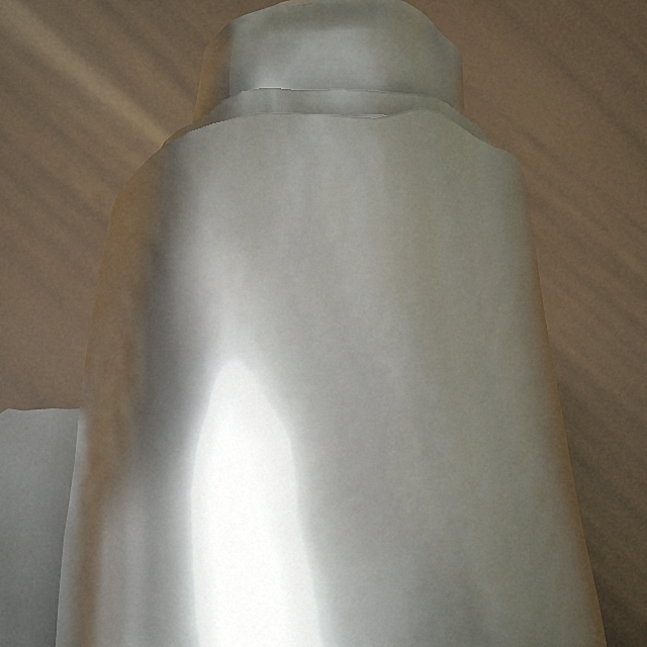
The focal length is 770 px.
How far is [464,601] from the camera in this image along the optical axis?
2.17 inches

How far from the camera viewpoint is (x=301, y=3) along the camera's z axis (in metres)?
0.085

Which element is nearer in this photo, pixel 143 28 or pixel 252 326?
pixel 252 326

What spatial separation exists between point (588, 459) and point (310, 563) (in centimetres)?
14.4

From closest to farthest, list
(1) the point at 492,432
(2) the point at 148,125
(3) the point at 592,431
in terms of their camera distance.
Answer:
(1) the point at 492,432
(3) the point at 592,431
(2) the point at 148,125

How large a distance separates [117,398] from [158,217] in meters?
0.017

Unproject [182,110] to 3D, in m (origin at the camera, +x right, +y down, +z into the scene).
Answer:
(-0.039, -0.059, 0.213)

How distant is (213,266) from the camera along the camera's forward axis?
6.6cm

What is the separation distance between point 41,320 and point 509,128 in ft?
0.451

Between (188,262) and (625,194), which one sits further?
(625,194)

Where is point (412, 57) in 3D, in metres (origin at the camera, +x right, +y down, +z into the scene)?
(0.010, -0.029, 0.083)

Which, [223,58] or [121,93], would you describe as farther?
[121,93]

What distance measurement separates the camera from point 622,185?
0.216 metres

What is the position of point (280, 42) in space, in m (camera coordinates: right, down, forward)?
(-0.005, -0.030, 0.083)

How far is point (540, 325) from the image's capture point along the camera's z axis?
0.238ft

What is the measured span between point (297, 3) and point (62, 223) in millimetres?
128

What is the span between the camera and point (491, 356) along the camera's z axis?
65 millimetres

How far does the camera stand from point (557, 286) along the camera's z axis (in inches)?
7.91

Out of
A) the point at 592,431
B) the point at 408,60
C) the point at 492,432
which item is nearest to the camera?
the point at 492,432

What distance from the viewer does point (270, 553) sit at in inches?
2.20

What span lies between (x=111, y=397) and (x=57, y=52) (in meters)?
0.180

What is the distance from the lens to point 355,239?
2.61 inches

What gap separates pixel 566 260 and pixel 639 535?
2.82 inches
